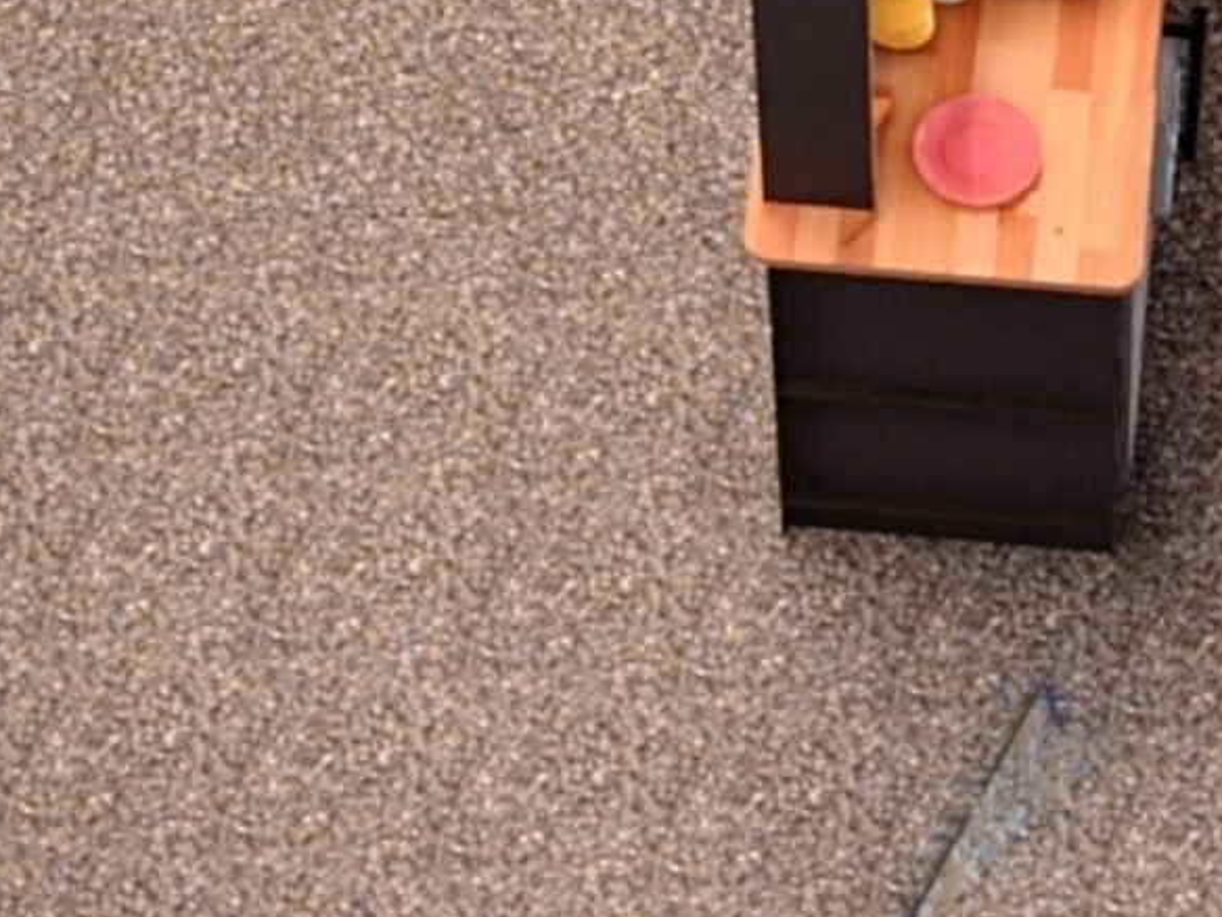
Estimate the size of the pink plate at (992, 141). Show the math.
True size ≈ 9.6 cm
Opposite edges: (912, 149), (1041, 149)
Size in the image = 1041 - 912 = 129 px
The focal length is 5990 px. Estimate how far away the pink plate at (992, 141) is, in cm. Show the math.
Depth = focal length × true size / size in the image = 5990 × 9.6 / 129 = 445.8 cm
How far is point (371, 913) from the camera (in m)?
4.703
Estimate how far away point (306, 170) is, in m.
5.079
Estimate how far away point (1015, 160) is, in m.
4.437
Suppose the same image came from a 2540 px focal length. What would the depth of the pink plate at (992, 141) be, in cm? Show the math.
Depth = focal length × true size / size in the image = 2540 × 9.6 / 129 = 189.0 cm
